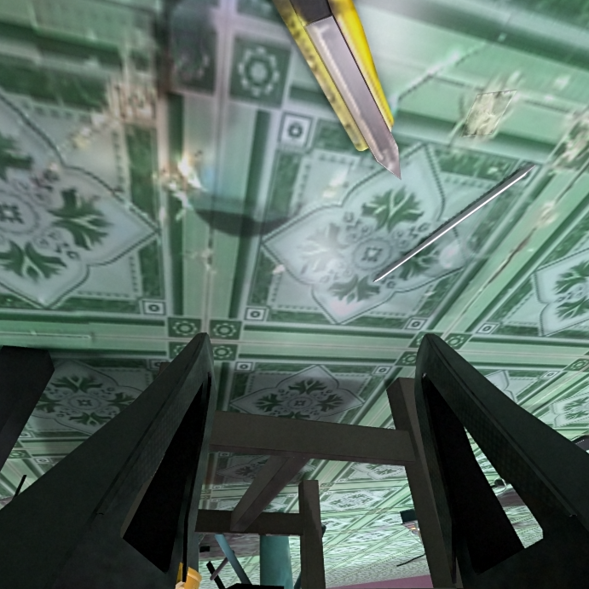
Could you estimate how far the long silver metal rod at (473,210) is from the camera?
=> 294 millimeters.
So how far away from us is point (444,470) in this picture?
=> Around 98 millimeters.
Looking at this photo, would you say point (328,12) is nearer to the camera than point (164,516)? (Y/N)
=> N
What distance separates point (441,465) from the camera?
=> Roughly 96 millimeters from the viewpoint.
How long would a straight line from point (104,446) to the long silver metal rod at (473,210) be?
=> About 315 millimeters apart.
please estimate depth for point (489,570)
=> Roughly 78 millimeters.
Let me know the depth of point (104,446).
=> About 66 millimeters.
